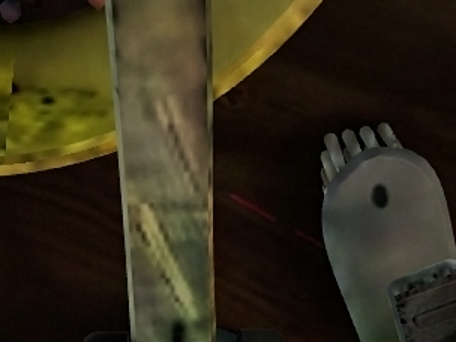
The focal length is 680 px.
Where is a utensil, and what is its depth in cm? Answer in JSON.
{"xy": [164, 276], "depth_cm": 9.3}
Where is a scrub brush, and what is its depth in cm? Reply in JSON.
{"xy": [401, 203], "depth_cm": 19.5}
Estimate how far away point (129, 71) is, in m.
0.077
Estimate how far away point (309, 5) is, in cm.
12.7
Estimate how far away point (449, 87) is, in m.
0.207
